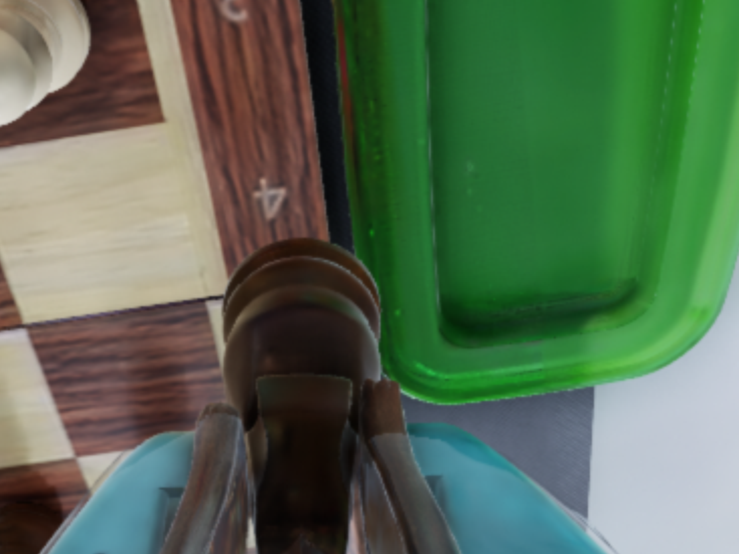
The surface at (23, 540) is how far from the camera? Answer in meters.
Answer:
0.136 meters.
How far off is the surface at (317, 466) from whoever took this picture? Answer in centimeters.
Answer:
6.4 centimeters.
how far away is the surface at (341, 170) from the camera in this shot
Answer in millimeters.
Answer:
149 millimeters.
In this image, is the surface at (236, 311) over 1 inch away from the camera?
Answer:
Yes.
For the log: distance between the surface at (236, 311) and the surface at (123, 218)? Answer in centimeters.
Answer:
4.3 centimeters.
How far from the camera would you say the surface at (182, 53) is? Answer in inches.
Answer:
4.2 inches.
